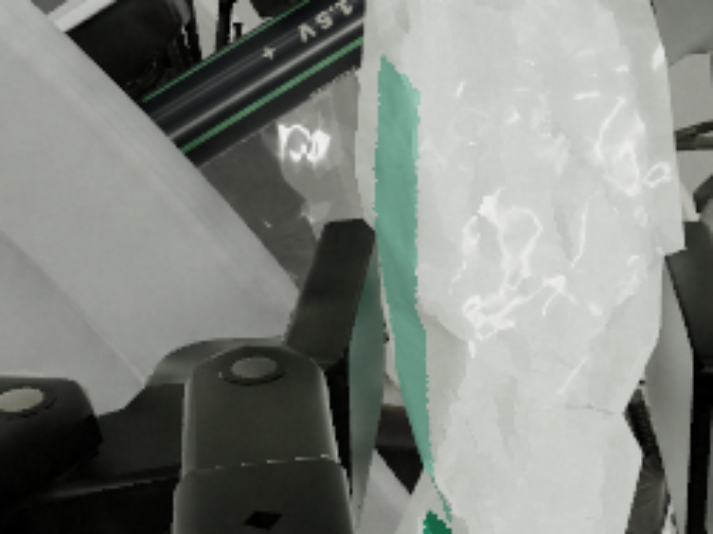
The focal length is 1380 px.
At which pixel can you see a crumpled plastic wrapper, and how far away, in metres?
(498, 248), 0.143 metres

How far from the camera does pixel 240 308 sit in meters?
0.187

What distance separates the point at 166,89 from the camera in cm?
21.6

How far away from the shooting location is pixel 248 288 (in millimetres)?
186

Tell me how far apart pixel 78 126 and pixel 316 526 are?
10.1 cm

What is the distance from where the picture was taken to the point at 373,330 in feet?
0.500

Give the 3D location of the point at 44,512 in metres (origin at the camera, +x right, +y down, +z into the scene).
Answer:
(-0.025, 0.020, 0.113)

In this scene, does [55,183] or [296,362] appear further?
[55,183]

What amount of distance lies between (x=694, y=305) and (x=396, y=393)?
0.125 metres

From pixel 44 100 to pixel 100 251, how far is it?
0.021 metres

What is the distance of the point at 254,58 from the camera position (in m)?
0.214

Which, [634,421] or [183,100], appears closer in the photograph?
[183,100]

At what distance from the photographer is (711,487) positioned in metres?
0.126

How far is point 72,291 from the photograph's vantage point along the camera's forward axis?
0.188 m

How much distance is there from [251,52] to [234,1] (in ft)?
0.054

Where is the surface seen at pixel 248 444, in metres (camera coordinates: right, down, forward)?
(-0.008, 0.014, 0.108)

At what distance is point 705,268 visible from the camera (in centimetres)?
14.2

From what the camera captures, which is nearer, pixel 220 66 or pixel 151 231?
pixel 151 231
